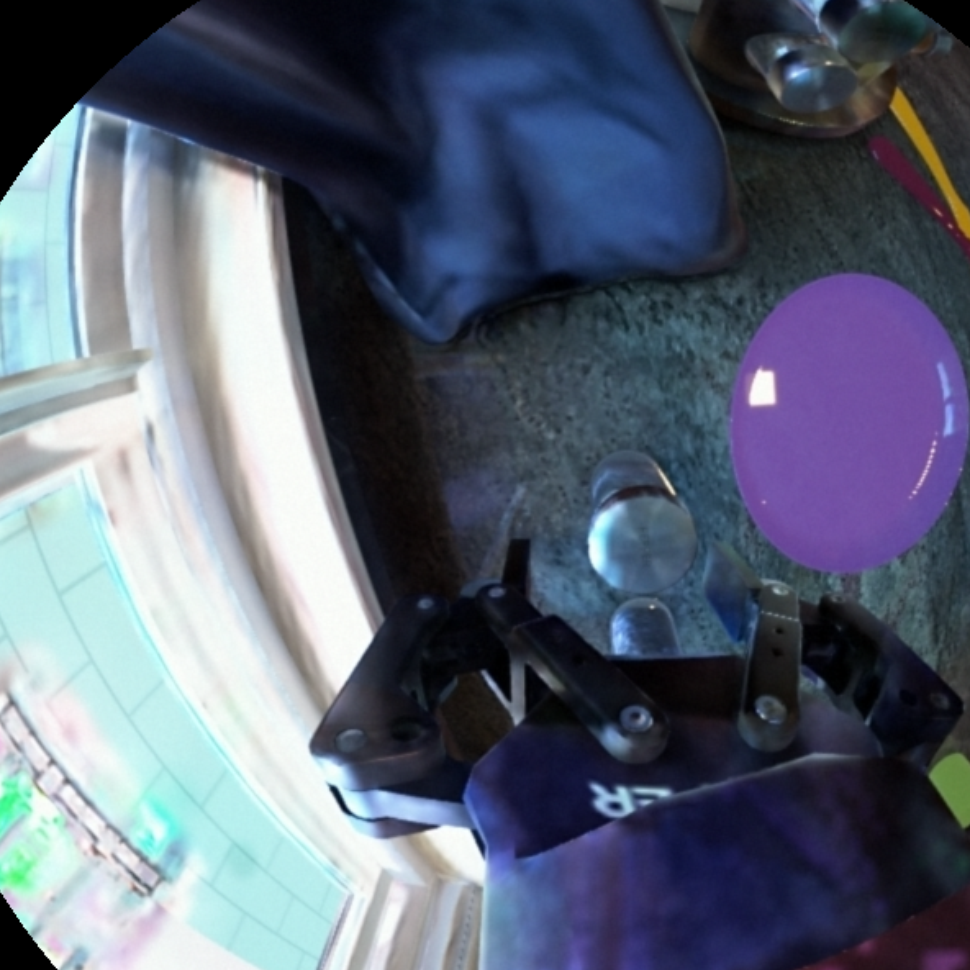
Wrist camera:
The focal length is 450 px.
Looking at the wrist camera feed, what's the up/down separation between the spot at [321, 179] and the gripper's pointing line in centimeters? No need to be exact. 17 up
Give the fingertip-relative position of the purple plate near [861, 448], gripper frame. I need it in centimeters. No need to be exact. 17 right, 4 up, 8 forward
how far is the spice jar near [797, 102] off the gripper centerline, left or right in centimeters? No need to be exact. 9 right
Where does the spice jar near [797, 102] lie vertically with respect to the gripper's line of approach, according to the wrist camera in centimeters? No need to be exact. 22 up
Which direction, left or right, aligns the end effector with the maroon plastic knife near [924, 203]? right
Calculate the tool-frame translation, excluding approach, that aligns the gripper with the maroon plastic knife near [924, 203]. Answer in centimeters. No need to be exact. 22 right, 21 up
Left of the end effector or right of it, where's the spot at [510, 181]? left
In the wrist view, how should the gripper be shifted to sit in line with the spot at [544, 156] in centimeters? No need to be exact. 3 left, 18 up
